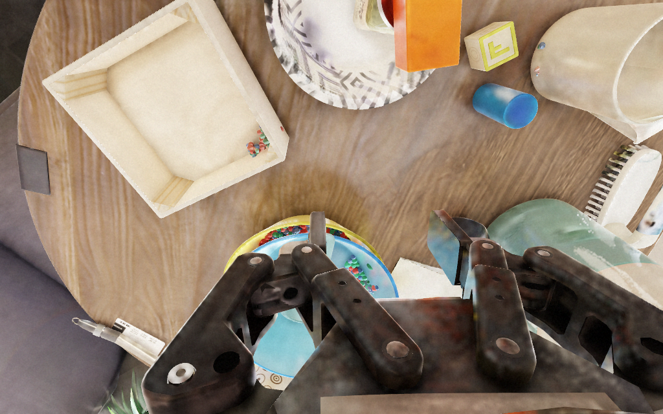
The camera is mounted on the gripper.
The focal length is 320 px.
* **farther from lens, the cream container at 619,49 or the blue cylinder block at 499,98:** the blue cylinder block
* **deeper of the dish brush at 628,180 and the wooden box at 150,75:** the dish brush
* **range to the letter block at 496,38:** 27 cm
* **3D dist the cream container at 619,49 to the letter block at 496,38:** 8 cm
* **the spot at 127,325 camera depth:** 44 cm
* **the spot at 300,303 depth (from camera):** 12 cm
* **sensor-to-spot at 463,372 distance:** 7 cm
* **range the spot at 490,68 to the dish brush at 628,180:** 22 cm
